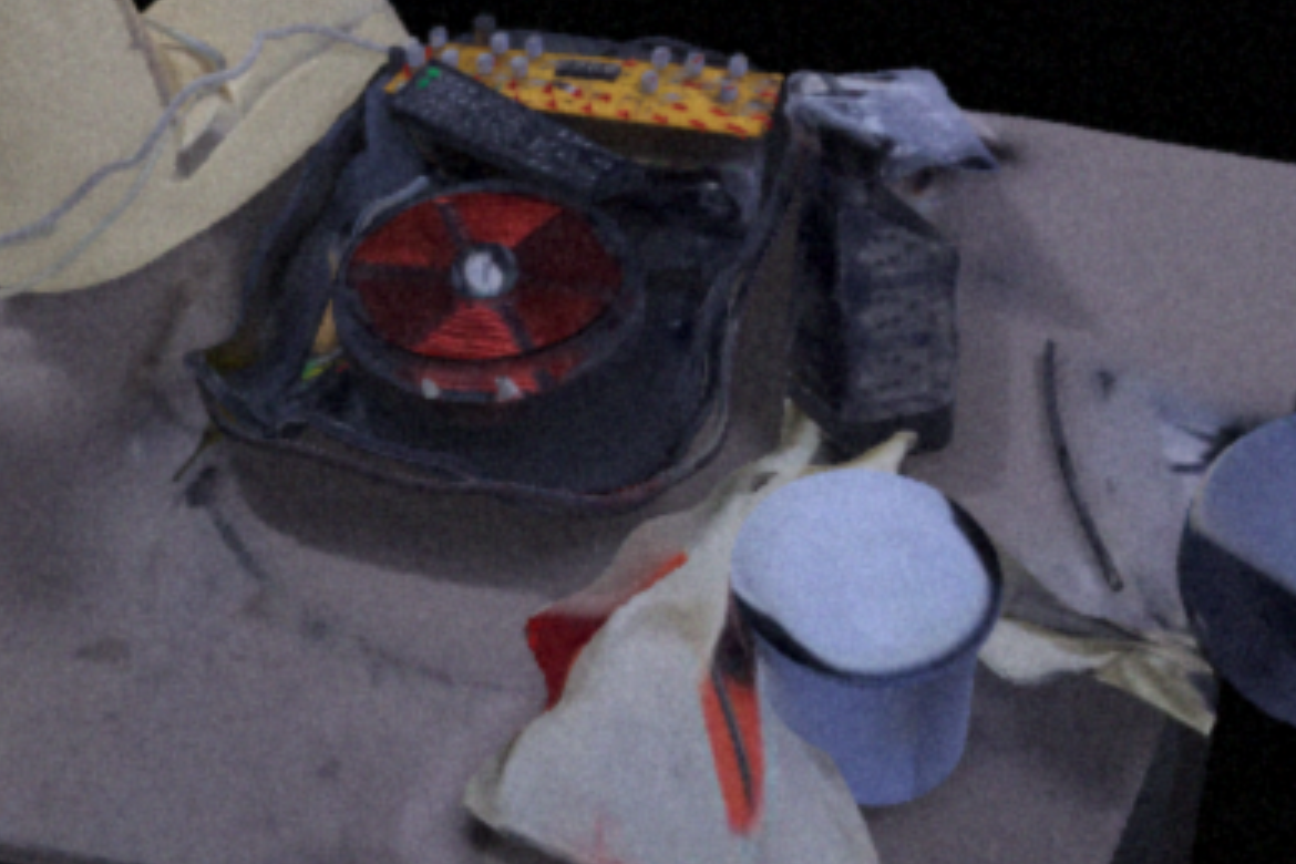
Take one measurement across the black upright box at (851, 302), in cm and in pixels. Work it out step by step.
Actual size ≈ 10.8 cm
Opposite edges: (791, 296), (960, 313)
Size in the image = √((960 − 791)² + (313 − 296)²) = 170 px
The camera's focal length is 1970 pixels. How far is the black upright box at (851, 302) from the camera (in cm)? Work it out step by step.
Depth = focal length × actual size ÷ size in the image = 1970 × 10.8 ÷ 170 = 125.2 cm
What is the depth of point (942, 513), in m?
0.990
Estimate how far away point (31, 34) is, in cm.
130.5
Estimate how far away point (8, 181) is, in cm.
136.8
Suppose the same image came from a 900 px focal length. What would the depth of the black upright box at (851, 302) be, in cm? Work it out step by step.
Depth = focal length × actual size ÷ size in the image = 900 × 10.8 ÷ 170 = 57.2 cm
